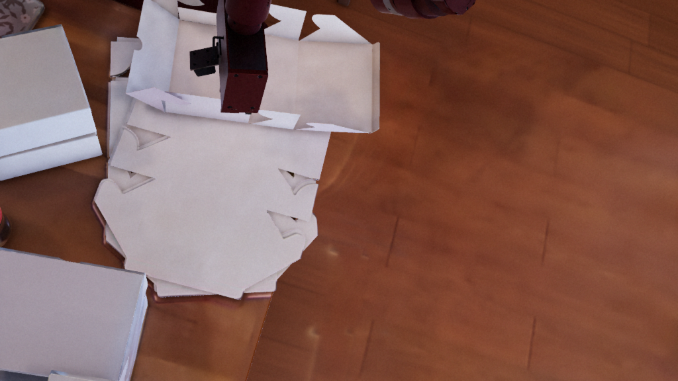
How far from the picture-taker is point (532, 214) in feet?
6.218

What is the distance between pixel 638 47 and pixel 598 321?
101.5 cm

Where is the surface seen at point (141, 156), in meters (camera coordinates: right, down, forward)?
(-0.276, -0.048, 0.887)

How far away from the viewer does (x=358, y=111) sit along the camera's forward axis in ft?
3.177

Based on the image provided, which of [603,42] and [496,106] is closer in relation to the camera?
[496,106]

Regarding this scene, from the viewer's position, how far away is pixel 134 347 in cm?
76.5

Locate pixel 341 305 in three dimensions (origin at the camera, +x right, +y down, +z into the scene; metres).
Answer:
(0.006, 0.303, 1.665)

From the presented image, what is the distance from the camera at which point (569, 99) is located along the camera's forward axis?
2.079m

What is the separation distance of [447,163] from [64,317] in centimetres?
138.0

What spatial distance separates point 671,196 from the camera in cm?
203.9

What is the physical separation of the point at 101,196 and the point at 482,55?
150.5 centimetres

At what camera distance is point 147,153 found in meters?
0.890

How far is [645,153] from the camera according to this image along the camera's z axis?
6.807 feet

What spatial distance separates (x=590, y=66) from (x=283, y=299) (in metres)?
1.322

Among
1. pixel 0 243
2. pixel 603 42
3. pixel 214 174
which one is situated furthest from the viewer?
pixel 603 42

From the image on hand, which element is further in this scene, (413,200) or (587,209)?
(587,209)

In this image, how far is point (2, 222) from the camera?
30.39 inches
